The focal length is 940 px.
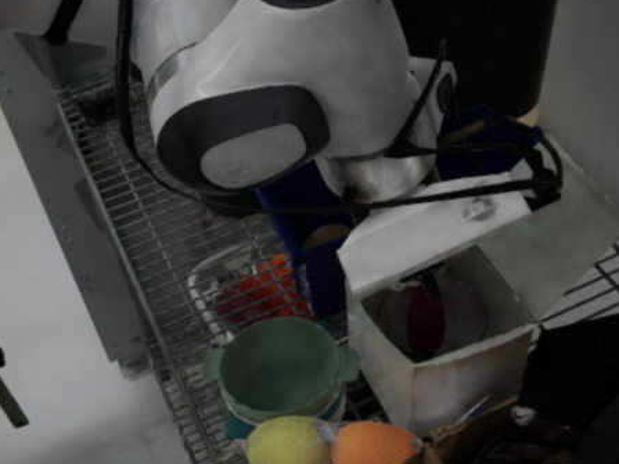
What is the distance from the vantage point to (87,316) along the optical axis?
2.074m

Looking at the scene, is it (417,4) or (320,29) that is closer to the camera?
(320,29)

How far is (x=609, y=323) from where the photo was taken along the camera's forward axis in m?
0.678

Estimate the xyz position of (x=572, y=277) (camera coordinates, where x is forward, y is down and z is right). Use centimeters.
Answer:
(83.8, 4.1, 23.6)

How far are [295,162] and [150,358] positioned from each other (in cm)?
123.7

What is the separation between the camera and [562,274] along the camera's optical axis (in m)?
0.845

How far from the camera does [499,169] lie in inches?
44.89

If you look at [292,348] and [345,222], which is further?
[345,222]

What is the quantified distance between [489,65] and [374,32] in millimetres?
608

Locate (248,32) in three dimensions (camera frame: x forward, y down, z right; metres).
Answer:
(0.570, -0.120, -0.037)

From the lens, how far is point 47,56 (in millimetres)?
1353

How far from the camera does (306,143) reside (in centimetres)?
60.1

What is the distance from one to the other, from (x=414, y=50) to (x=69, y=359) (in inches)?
47.23

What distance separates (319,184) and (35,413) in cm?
110.6

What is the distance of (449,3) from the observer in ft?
3.481

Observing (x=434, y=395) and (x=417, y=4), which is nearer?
(x=434, y=395)

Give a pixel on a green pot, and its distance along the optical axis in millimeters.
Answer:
(262, 362), 974 millimeters

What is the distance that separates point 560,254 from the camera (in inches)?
33.54

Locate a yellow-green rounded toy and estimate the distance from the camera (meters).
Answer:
[276,450], 0.824 meters
